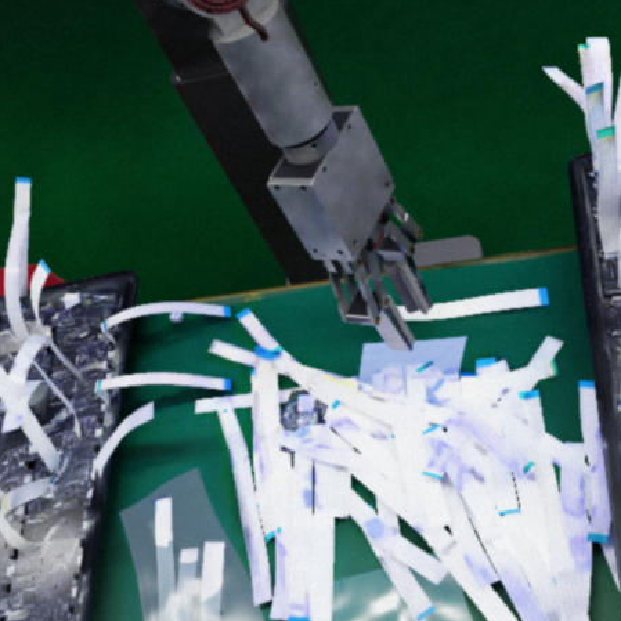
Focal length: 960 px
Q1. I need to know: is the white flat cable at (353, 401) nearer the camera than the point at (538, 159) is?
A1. yes

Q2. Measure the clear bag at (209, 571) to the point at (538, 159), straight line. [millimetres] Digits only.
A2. 1509

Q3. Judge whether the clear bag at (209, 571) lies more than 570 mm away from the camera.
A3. yes

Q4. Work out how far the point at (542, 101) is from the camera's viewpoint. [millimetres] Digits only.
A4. 2186

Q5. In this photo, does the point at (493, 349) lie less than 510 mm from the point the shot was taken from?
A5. no

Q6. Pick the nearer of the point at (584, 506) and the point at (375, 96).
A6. point at (584, 506)

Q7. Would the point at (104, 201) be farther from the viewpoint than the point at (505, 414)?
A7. yes

